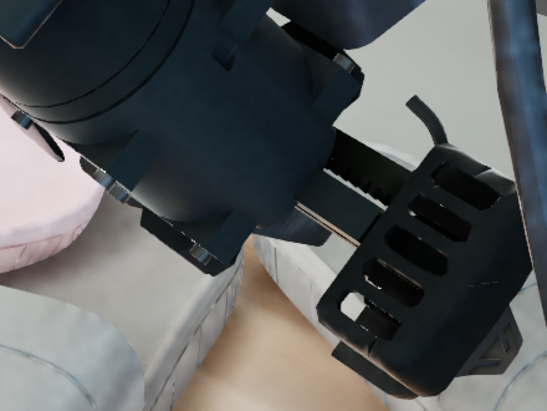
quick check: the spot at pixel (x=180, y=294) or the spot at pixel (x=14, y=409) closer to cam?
spot at pixel (x=14, y=409)
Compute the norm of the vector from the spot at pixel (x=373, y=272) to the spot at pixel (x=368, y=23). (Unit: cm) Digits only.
6.3
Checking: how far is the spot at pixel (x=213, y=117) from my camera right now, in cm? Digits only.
50.0
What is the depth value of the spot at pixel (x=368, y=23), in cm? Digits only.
52.8
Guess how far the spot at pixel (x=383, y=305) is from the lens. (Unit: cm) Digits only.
49.3
